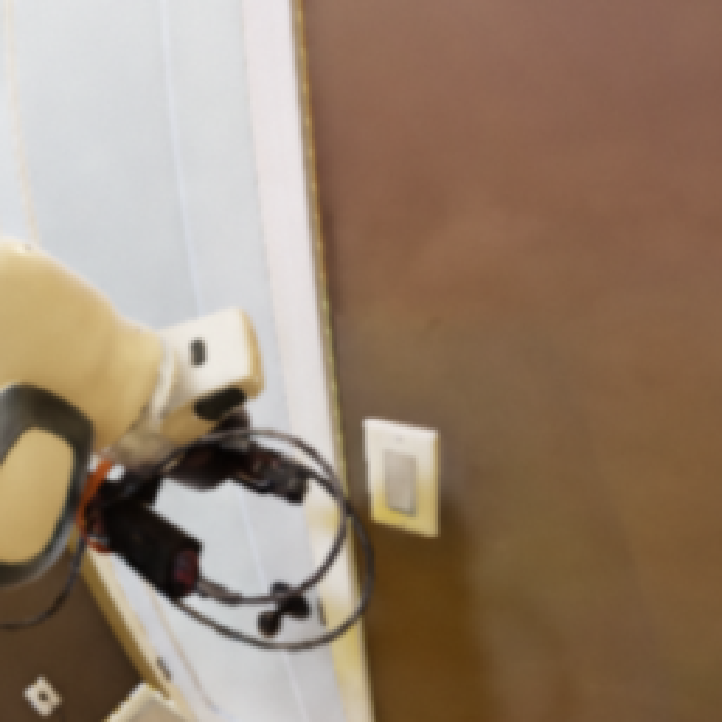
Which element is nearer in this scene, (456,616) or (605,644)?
(605,644)

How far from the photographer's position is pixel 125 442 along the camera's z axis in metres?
0.270

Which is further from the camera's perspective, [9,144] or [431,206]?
[9,144]

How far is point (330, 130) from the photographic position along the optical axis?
1.289 ft

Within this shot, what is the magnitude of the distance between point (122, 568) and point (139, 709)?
0.774m

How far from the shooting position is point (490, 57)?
313 millimetres

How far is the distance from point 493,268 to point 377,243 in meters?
0.096

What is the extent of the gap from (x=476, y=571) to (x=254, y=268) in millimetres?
372

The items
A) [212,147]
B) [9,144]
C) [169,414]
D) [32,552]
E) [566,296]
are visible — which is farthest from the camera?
[9,144]

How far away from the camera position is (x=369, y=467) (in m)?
0.488

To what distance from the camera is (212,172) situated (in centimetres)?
46.6

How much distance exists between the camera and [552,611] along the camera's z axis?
1.453 feet

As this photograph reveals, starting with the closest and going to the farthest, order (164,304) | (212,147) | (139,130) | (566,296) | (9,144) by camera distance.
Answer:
(566,296), (212,147), (139,130), (164,304), (9,144)

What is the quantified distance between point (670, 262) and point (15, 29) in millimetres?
908

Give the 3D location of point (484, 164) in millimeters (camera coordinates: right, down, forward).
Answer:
(86, -143, 344)

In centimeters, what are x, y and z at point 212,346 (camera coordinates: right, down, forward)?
(-8.8, -1.0, 29.8)

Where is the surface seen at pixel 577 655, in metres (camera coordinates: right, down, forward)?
(0.233, 0.305, 0.444)

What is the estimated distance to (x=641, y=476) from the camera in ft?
1.170

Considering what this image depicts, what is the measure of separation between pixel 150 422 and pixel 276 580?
472 millimetres

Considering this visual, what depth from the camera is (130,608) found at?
1.042m

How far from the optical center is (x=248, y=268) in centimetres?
48.6

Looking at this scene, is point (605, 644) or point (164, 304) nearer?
point (605, 644)

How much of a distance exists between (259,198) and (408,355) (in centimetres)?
19.8
